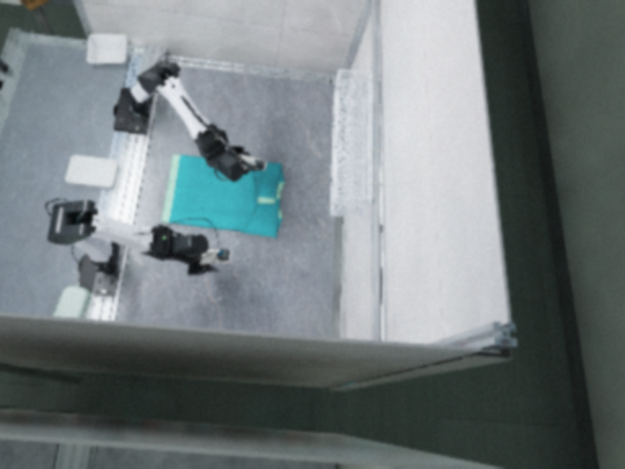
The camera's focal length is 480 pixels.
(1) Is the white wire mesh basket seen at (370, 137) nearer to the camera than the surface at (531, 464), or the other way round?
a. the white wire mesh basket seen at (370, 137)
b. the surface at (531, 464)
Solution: a
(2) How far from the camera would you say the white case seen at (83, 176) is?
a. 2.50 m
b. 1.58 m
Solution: b
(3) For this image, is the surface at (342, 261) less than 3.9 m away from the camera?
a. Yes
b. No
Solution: a
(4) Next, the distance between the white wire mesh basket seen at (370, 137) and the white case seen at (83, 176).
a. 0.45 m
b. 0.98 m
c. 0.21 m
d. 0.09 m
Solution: b
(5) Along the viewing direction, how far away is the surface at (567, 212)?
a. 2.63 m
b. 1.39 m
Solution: a
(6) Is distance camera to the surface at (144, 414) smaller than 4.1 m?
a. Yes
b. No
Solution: a
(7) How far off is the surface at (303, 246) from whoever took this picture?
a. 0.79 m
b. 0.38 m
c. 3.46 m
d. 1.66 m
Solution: d
